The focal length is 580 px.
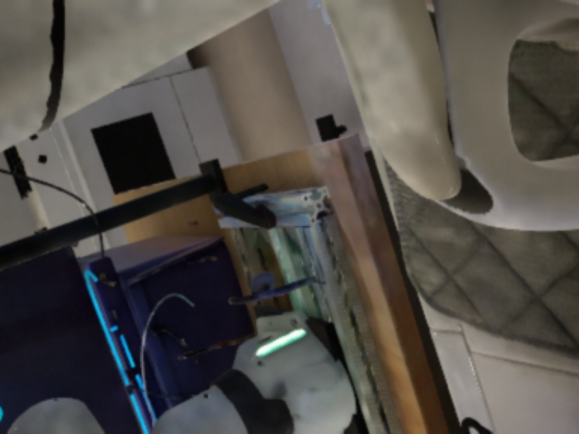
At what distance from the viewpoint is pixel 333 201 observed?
0.698 meters

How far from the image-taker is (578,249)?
1.053 ft

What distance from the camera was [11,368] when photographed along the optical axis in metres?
0.884

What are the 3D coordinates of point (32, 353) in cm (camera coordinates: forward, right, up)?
(90.3, -40.7, -21.6)

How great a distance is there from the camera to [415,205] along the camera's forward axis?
41.5cm

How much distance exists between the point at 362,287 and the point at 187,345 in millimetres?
378

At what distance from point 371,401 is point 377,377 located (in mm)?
30

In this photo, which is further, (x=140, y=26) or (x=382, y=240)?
(x=382, y=240)

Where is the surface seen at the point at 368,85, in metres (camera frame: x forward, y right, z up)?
(0.132, 0.018, 0.029)

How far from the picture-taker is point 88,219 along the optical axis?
0.846 metres

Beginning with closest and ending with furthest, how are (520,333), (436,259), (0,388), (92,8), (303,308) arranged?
(92,8), (520,333), (436,259), (303,308), (0,388)

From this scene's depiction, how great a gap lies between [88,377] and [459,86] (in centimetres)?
95.0

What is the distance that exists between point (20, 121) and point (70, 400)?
0.664 m

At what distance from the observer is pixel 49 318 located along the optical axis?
921 mm

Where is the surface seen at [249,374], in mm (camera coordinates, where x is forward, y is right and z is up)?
(723, -50, -195)

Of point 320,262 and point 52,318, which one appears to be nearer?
point 320,262

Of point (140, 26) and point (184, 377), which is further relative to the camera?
point (184, 377)

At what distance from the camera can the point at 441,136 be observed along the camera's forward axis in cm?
12.4

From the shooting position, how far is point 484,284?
1.264 feet

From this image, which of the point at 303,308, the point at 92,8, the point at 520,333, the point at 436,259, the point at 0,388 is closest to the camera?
the point at 92,8

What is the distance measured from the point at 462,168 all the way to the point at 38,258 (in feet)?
2.920

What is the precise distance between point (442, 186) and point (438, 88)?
0.023 meters

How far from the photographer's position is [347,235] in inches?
27.54
